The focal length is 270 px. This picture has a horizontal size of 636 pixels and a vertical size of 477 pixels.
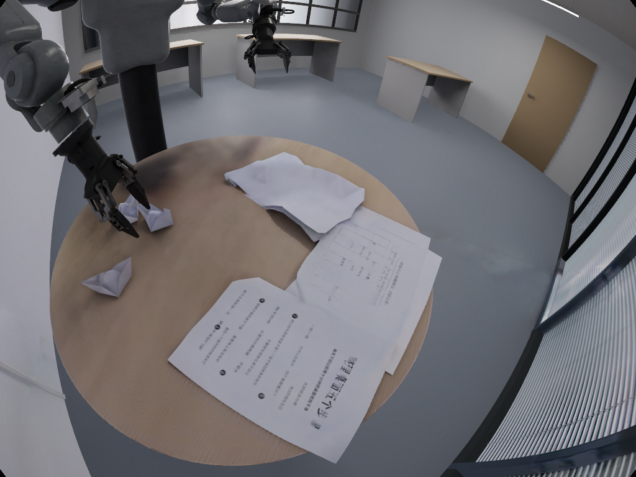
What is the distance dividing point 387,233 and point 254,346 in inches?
14.14

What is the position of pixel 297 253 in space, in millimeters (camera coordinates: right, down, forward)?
(-38, 29, 506)

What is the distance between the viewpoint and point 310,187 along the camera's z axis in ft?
2.117

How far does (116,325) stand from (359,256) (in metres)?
0.461

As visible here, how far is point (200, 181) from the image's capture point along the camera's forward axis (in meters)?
0.612

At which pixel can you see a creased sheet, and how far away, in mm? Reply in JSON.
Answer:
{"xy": [320, 212], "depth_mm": 576}

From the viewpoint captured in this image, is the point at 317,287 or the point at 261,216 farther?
the point at 261,216

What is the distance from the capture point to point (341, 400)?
1.091ft

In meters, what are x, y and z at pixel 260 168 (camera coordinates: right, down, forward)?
(-0.144, -0.175, 0.654)

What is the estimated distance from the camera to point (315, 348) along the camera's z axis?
38.4 centimetres

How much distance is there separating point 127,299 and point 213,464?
0.302 metres

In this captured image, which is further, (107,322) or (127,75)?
(127,75)

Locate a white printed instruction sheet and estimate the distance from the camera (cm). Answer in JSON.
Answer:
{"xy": [318, 407], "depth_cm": 32.3}

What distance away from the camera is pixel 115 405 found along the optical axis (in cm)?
26.0

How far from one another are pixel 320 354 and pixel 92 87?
48.9 cm

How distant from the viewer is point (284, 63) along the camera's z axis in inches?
25.43

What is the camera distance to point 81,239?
0.437 meters

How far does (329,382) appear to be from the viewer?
350mm

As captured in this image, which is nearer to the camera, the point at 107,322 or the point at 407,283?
the point at 107,322
